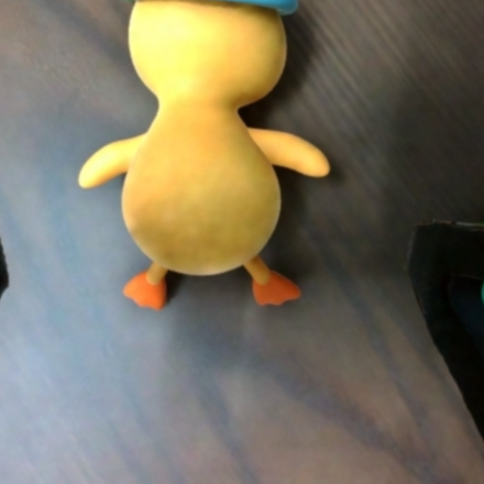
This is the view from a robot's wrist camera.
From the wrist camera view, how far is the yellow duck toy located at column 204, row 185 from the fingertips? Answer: About 1.7 centimetres.
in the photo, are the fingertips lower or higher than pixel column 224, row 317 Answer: Higher.
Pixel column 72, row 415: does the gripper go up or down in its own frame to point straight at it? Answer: Down.
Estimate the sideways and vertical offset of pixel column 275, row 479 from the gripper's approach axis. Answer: Right by 2.3 centimetres / down by 10.1 centimetres.
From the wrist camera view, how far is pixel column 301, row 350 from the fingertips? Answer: About 7.7 centimetres.
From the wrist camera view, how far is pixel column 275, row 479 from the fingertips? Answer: About 10.5 centimetres.
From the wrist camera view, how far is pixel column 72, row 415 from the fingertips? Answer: About 9.8 centimetres.
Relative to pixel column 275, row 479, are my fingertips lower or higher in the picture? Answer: Higher.
